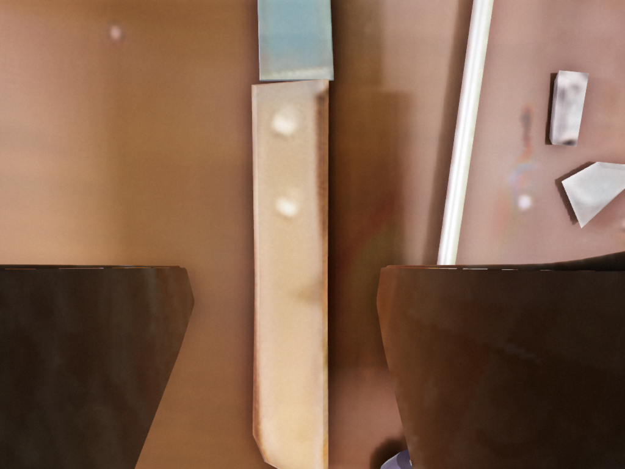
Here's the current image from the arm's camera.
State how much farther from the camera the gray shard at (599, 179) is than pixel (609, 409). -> 8.4 centimetres.
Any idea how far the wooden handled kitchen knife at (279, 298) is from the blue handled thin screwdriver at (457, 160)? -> 5.8 centimetres.
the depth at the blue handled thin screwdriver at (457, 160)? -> 10.2 centimetres.
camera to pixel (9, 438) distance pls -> 4.1 centimetres.
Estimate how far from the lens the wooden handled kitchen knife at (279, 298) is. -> 10.9 centimetres.
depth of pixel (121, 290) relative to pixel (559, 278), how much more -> 3.3 centimetres.
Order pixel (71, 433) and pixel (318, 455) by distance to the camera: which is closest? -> Pixel (71, 433).
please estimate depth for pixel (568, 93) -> 10.5 centimetres.
